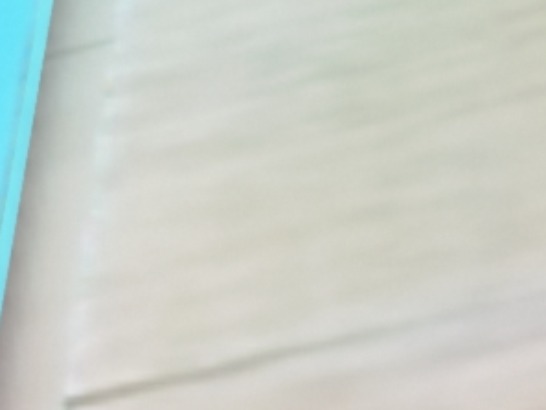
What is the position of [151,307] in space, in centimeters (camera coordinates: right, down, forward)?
(-3.2, 2.7, 30.6)

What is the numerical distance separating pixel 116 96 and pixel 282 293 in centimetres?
7.7

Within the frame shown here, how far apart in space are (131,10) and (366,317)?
11.8cm

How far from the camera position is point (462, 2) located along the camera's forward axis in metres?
0.348

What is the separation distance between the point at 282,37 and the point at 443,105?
0.052 m

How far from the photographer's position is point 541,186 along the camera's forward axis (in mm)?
320

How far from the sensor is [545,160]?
0.324 m

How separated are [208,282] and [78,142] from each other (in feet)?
0.185

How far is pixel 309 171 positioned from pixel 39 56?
8.0 centimetres

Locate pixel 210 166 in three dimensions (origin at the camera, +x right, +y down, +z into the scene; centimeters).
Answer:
(-1.7, -1.1, 32.5)

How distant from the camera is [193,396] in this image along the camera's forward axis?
0.970ft

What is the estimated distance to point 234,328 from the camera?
0.303 m

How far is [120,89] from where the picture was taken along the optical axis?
0.336m

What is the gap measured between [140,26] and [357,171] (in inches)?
3.10

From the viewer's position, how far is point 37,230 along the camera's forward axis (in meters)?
0.317

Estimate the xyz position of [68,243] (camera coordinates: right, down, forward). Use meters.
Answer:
(-0.054, 0.010, 0.315)

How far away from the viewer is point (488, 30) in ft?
1.127

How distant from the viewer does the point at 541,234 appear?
314mm
